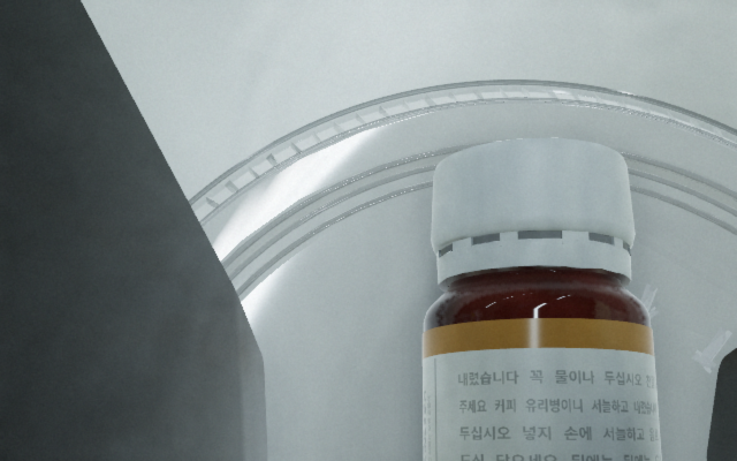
Does the spot at (275,83) lie closer than 37 millimetres to the tips of the claw?
=> no
Where is the spot at (321,96) relative to my fingertips, in my own frame (millimetres)? Tell me briefly.
=> 18 millimetres left, 22 millimetres up and 44 millimetres forward.
fingertips—the spot at (480,13) distance (millimetres)? Tell me briefly.
=> Something like 60 millimetres.
